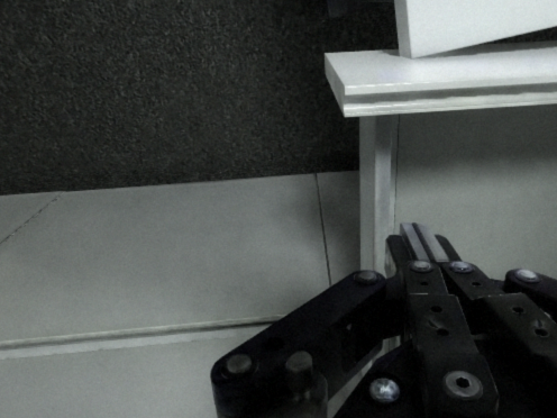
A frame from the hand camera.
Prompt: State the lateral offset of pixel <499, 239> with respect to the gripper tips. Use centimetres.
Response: 15.4 centimeters to the right.

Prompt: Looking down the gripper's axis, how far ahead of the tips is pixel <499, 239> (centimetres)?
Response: 23.6 centimeters.

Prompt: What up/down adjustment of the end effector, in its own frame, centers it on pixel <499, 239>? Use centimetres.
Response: 10.5 centimeters down.

